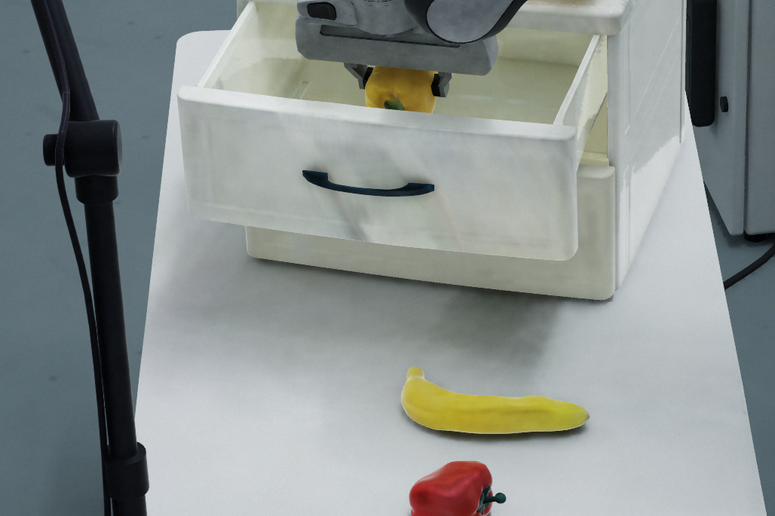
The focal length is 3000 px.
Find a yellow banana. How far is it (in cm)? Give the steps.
Location: (457, 407)
Edge pixels: (401, 392), (562, 430)
Apparent span = √((562 − 401)² + (430 − 392)²) = 165 px
True span ≈ 16.3 cm
Depth = focal length × true span ÷ apparent span = 3000 × 16.3 ÷ 165 = 296.4 cm
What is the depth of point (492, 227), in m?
2.915
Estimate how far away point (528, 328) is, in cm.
309.3
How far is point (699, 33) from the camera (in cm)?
451.3
